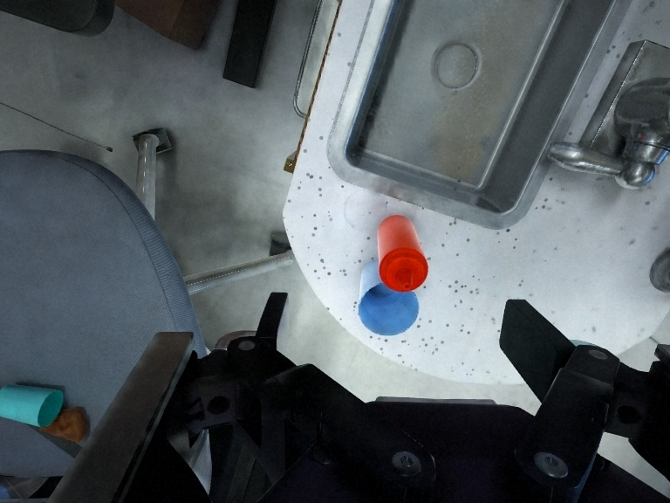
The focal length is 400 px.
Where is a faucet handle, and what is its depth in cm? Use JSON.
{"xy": [631, 178], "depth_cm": 29.7}
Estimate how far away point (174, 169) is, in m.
0.91
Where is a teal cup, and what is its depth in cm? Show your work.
Location: (27, 409)
Opposite edges: (28, 423), (32, 387)
Size in pixels = sqrt((32 - 28)^2 + (423 - 387)^2) = 36 px
Real size ≈ 4.6 cm
Depth = focal length * real size / size in pixels = 400 * 4.6 / 36 = 51.1 cm
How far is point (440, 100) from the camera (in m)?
0.39
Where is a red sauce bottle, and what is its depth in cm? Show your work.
Location: (399, 231)
Opposite edges: (378, 254), (422, 252)
Size in pixels = sqrt((422 - 378)^2 + (254 - 252)^2) = 44 px
Real size ≈ 3.3 cm
Depth = focal length * real size / size in pixels = 400 * 3.3 / 44 = 30.0 cm
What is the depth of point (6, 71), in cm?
84.5
